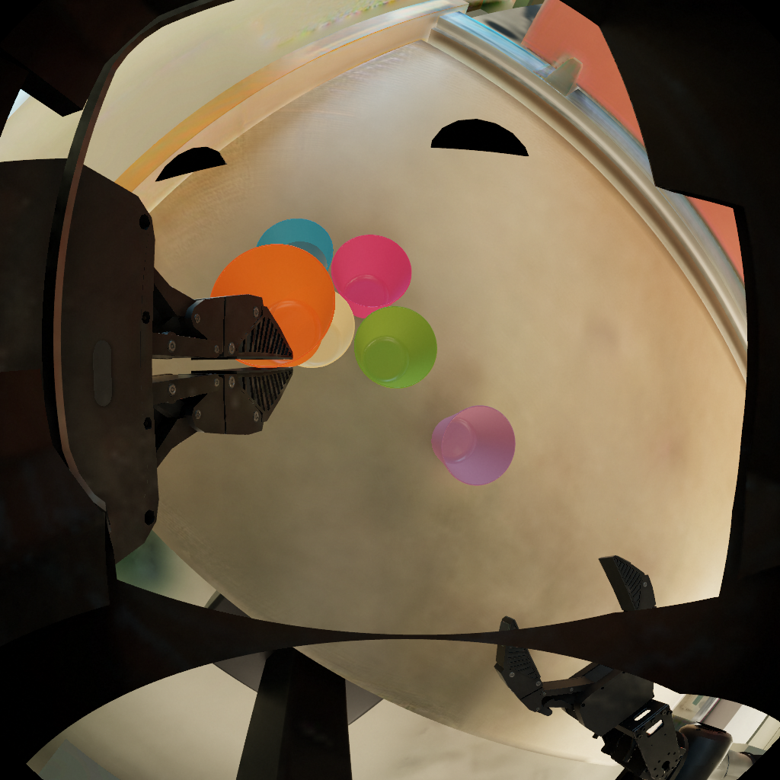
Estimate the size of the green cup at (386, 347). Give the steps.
True size ~ 8.0 cm
Endpoints: (354, 347), (437, 347)
Size in pixels = 437 - 354 = 83 px
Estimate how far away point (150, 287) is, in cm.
6.8
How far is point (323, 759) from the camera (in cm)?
37.8
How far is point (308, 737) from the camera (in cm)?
41.6
